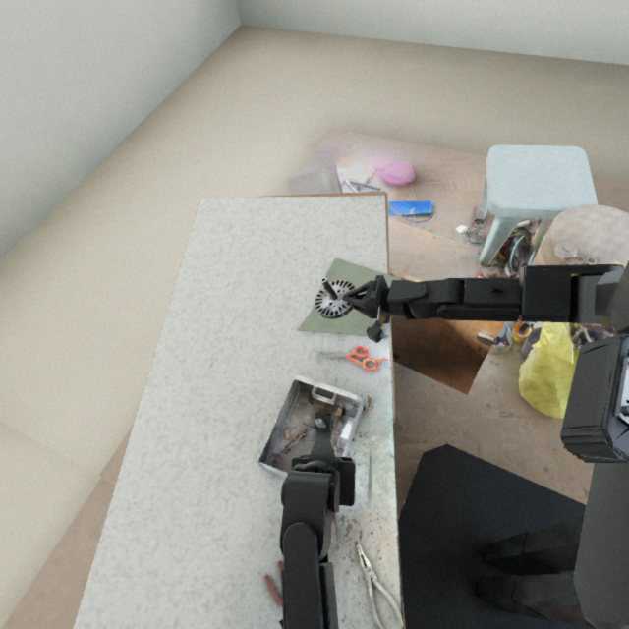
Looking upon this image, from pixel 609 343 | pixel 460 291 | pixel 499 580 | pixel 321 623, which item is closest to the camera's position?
pixel 609 343

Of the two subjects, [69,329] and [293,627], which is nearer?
[293,627]

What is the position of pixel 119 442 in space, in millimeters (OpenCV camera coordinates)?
(-835, 549, 1808)

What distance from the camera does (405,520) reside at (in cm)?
130.8

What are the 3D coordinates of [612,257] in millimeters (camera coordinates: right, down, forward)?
(1069, -203, 1513)

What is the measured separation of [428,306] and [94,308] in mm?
1943

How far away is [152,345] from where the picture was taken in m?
2.056

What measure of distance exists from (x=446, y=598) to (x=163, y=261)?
1.998m

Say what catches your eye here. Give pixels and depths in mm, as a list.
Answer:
- steel pliers (370,572): 798 mm
- grey slotted disc (328,299): 997 mm
- scissors (336,355): 1057 mm
- pale blue-green stool (514,172): 1846 mm
- pink rounded block (393,172): 2452 mm

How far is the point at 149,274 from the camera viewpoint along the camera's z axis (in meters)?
2.306

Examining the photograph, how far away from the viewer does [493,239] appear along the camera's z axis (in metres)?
1.936

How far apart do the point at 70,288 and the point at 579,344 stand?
7.858 ft

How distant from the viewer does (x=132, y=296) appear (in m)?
2.237

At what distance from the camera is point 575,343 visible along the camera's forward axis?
4.345 feet

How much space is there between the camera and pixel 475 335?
4.098ft

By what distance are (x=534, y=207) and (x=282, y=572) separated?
67.13 inches

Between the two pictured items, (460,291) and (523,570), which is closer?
(460,291)

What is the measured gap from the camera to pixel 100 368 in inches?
79.47
